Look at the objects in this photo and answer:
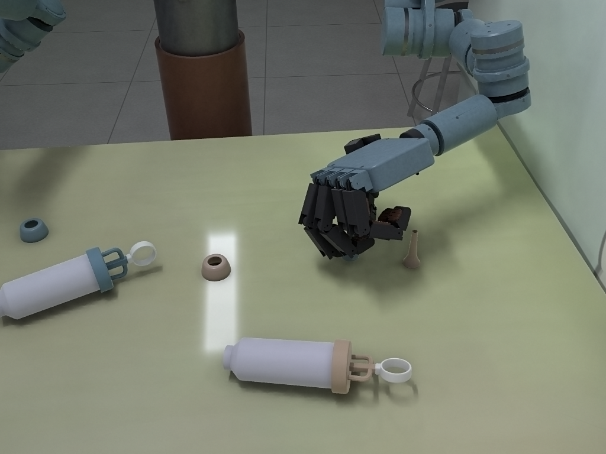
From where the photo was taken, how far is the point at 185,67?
109.3 centimetres

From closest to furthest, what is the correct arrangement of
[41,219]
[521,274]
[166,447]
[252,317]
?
[166,447]
[252,317]
[521,274]
[41,219]

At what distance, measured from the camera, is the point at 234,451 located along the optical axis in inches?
24.90

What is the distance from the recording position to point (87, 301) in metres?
0.80

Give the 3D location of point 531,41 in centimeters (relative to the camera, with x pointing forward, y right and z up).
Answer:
(97.1, 34.0, 27.6)

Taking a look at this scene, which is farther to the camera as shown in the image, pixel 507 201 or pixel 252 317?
pixel 507 201

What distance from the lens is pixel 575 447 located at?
2.065 feet

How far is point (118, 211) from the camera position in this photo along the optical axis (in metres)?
0.94

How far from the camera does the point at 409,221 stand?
2.982ft

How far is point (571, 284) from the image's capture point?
0.81 metres

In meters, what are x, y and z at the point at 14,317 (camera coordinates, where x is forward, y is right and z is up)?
(0.758, -0.334, -0.105)

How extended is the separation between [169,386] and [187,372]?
0.03 m

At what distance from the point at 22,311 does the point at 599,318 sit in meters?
0.67

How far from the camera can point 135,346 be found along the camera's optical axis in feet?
2.43

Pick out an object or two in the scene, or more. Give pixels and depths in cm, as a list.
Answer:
- white cylinder (245, 360): 67.0 cm
- blue ring collar (28, 227): 90.5 cm
- pinkish-brown ring collar (208, 271): 81.5 cm

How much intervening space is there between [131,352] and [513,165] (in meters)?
0.64

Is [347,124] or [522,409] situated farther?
[347,124]

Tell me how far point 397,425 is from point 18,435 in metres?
0.38
